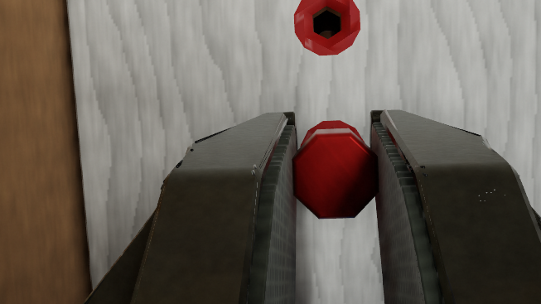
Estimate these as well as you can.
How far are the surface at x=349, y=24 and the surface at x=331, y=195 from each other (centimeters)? The direct distance between the surface at x=349, y=24 and the surface at x=331, y=195 works out to 4.3 centimeters.
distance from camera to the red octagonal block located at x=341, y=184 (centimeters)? The camera sees the red octagonal block located at x=341, y=184 at a depth of 7.6 centimeters.
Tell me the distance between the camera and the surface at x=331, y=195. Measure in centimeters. In this image, the depth of the surface at x=331, y=195 is roughly 7.6 centimeters.
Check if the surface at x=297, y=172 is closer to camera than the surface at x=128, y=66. yes
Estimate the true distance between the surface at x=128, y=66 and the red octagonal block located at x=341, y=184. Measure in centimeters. The distance of the surface at x=128, y=66 from the red octagonal block located at x=341, y=184 is about 5.1 centimeters.
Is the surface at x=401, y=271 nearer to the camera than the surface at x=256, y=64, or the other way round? Of the surface at x=256, y=64 and the surface at x=401, y=271, the one in front from the camera's view is the surface at x=401, y=271.
